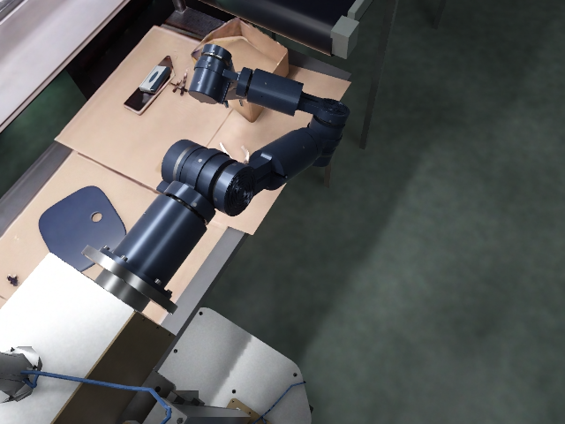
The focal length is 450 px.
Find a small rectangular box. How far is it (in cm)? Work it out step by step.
Location: (152, 78)
Endpoints: (146, 91), (165, 66)
Span in the image = sqrt((165 - 146)^2 + (91 - 66)^2) = 31 px
True span ≈ 10.8 cm
Depth = focal length * true span / span in the image = 450 * 10.8 / 31 = 156.8 cm
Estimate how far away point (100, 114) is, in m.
1.43
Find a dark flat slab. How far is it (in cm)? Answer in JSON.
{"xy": [135, 103], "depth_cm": 143.1}
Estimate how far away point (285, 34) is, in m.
1.22
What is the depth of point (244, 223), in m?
1.25
